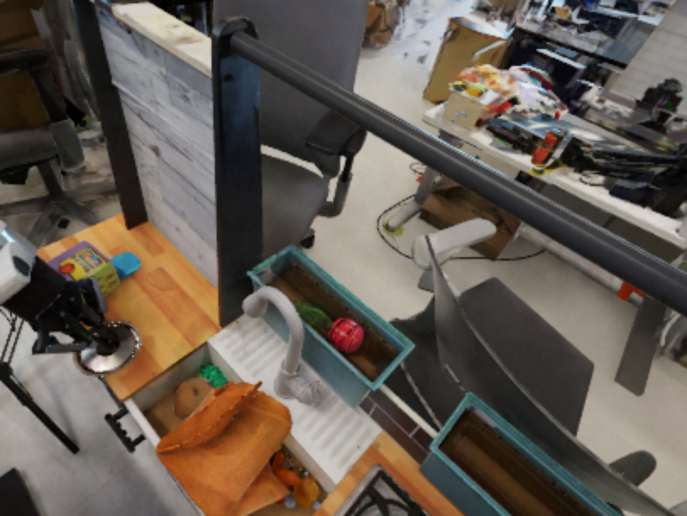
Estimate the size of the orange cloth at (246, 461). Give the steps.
Actual size: about 18.5 cm
Edge pixels: (200, 404), (277, 500)
Size in the image = sqrt((277 - 200)^2 + (500 - 404)^2) = 123 px
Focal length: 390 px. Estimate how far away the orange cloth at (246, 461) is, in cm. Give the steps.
Distance = focal length * actual size / size in the image = 390 * 18.5 / 123 = 58.7 cm
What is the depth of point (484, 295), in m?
0.994
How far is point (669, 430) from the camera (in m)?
1.330
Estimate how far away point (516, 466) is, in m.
0.498
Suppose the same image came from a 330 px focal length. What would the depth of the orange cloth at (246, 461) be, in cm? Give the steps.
Distance = focal length * actual size / size in the image = 330 * 18.5 / 123 = 49.6 cm
